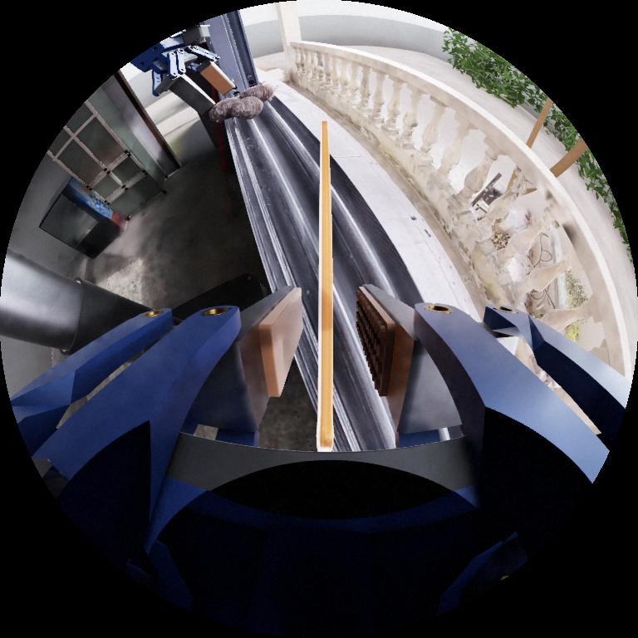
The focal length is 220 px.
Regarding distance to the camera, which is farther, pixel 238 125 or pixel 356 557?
pixel 238 125

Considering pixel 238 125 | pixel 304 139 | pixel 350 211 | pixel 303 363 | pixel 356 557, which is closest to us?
pixel 356 557

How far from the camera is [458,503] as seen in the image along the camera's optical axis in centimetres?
1.1

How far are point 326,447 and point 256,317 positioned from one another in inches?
3.42

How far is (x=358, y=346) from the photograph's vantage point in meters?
0.117

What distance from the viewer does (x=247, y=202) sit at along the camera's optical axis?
148 mm

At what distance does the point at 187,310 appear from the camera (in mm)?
852

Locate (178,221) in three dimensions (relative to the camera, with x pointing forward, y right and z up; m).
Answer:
(1.458, -1.180, 0.818)

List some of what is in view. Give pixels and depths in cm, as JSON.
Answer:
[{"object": "thin brown wooden stick", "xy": [326, 284], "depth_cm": 11.8}]

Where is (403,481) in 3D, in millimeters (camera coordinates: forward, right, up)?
(17, 9, -17)

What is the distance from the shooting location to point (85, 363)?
1.7 centimetres

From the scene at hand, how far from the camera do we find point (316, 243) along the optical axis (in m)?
0.154

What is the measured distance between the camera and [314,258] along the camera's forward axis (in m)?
0.129

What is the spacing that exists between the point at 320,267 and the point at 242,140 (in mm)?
220

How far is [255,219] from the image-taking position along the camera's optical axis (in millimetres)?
153

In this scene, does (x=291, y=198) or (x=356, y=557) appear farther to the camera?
(x=291, y=198)

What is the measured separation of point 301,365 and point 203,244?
1.593 meters

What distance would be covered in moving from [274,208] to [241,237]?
136.7cm
